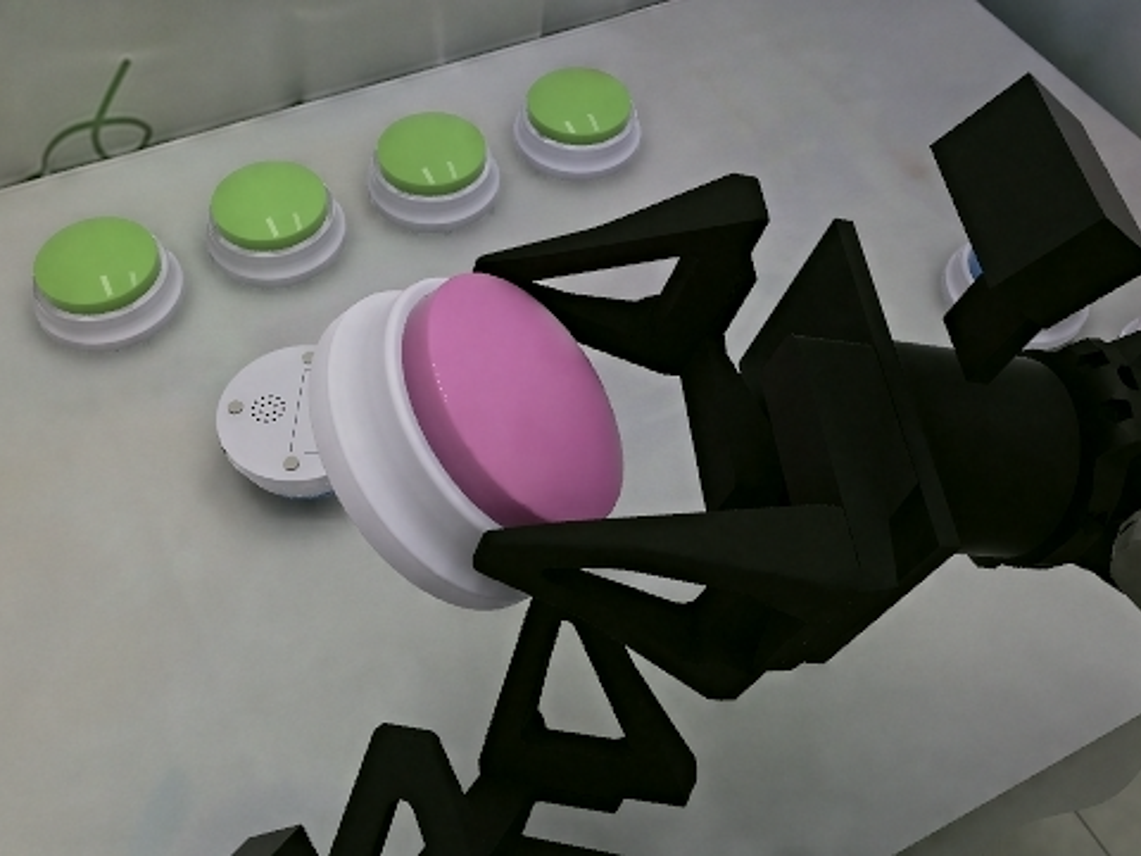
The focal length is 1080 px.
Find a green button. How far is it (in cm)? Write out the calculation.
Position in the image: (272, 224)
Opposite edges: (207, 224), (346, 224)
Size in pixels = 346 - 207 = 139 px
Physical size ≈ 8.4 cm
Depth = focal length · physical size / size in pixels = 1080 · 8.4 / 139 = 65.3 cm
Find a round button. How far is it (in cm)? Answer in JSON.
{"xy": [400, 395], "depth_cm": 24.1}
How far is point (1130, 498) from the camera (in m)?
0.312
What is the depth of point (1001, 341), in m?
0.246
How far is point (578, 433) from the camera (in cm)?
25.8
